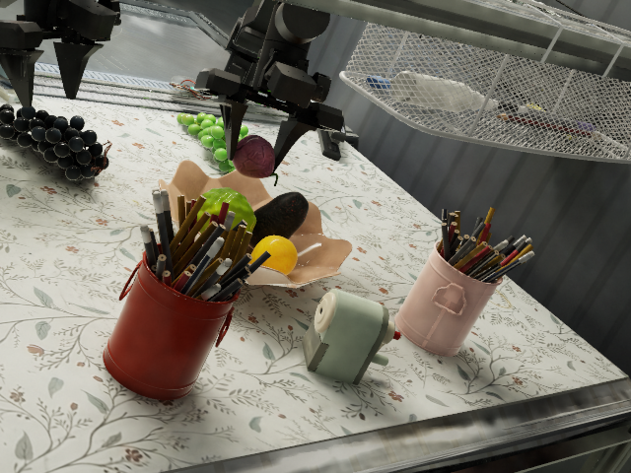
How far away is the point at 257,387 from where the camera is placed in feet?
3.372

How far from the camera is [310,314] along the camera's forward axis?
121.4cm

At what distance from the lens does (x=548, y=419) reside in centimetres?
128.6

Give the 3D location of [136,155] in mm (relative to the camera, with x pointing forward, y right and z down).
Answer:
(1399, -248, -113)

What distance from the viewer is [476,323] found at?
140.3cm

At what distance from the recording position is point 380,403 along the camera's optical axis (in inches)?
43.50

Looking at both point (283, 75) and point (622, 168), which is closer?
point (283, 75)

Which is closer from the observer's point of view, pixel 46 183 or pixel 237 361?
pixel 237 361

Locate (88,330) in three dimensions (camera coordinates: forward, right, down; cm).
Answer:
(98.5, -22.2, 9.2)

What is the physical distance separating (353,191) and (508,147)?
0.794m

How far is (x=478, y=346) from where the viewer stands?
134.1 centimetres

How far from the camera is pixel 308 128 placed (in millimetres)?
1267

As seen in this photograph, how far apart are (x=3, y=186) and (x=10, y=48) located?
0.517 feet

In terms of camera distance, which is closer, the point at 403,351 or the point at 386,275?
the point at 403,351

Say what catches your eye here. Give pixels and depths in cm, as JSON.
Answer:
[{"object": "black grapes", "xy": [56, 135], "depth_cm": 120.7}, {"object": "pale green pencil sharpener", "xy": [339, 324], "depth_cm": 107.5}, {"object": "white mesh hanging basket", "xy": [480, 141], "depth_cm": 82.9}, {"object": "red pencil cup", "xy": [153, 316], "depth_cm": 90.1}, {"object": "purple fruit", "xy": [257, 157], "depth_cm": 124.8}, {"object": "pink pencil cup", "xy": [423, 312], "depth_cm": 125.3}]

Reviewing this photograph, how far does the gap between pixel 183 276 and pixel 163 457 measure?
157mm

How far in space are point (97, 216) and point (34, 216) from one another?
8.6 centimetres

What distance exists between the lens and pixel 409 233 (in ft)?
5.230
